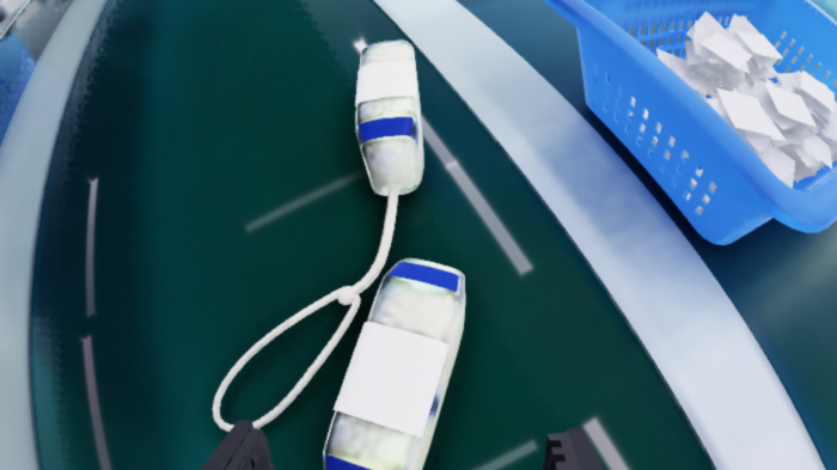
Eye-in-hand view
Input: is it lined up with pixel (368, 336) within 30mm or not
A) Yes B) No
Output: A) Yes
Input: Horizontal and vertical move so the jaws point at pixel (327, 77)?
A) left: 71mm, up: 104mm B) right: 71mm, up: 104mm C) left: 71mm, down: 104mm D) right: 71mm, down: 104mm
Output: A) left: 71mm, up: 104mm
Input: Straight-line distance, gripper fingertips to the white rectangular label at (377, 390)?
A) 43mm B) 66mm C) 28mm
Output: A) 43mm
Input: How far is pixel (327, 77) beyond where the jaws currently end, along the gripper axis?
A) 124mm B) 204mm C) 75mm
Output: B) 204mm
